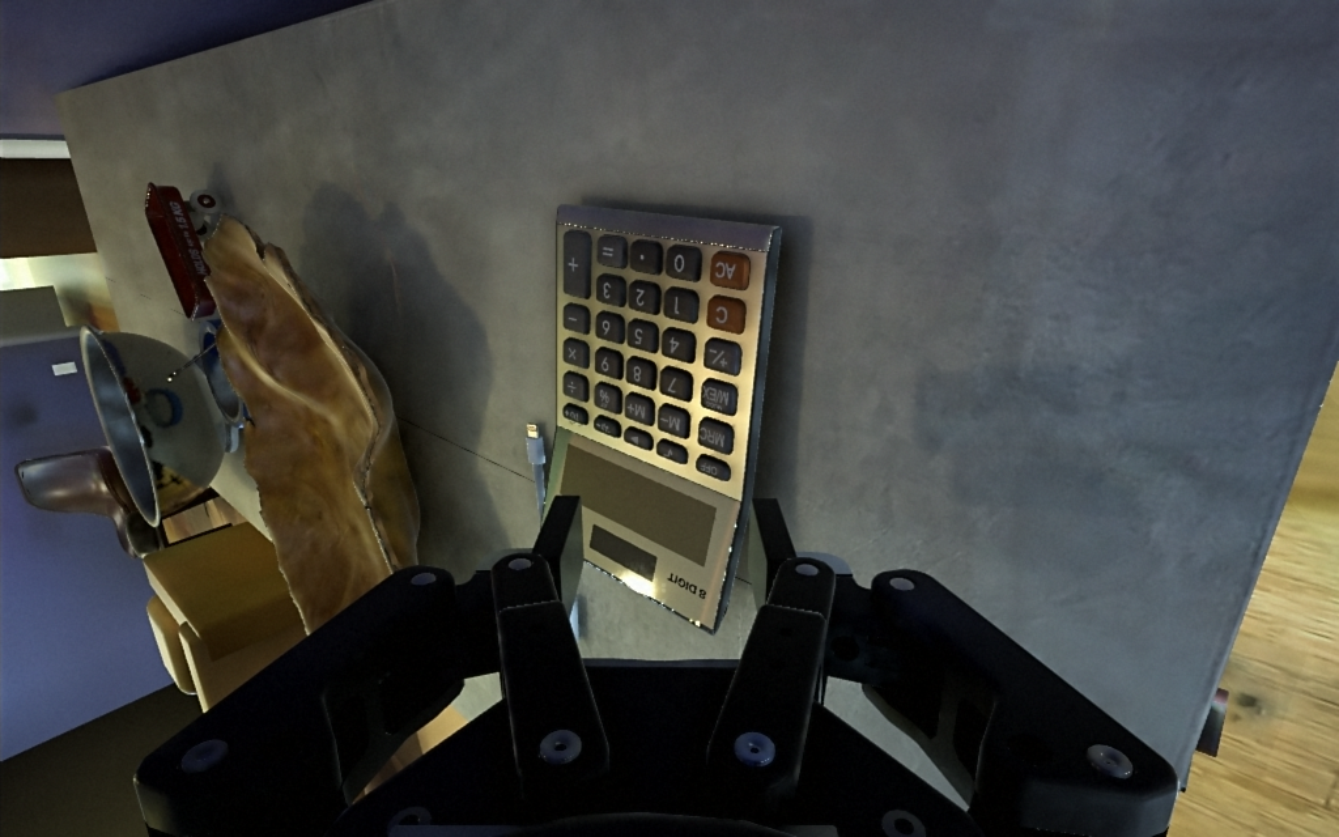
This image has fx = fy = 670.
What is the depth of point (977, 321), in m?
0.177
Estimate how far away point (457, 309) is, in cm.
34.5
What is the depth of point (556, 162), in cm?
26.8
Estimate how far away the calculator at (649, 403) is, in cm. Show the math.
Real size ≈ 14.1 cm
Edge pixels: (629, 588), (670, 214)
Size in the image = sqrt((670 - 629)^2 + (588 - 214)^2) = 376 px
Depth = focal length * real size / size in the image = 670 * 14.1 / 376 = 25.1 cm
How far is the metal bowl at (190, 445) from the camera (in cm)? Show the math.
Real size ≈ 16.6 cm
Edge pixels: (123, 332), (194, 499)
Size in the image = sqrt((194 - 123)^2 + (499 - 332)^2) = 181 px
Depth = focal length * real size / size in the image = 670 * 16.6 / 181 = 61.4 cm
